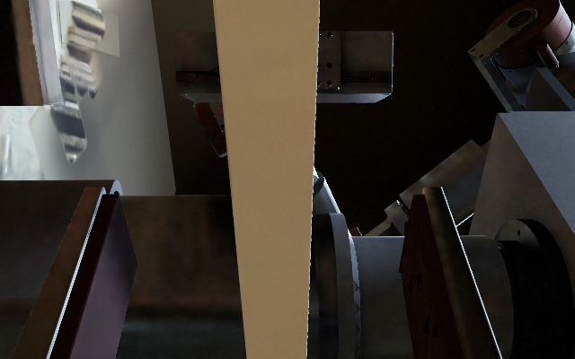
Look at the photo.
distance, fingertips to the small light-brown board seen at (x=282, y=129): 0.021 metres
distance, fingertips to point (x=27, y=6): 0.375 metres
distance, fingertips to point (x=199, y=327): 0.247 metres
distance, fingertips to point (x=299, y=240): 0.027 metres
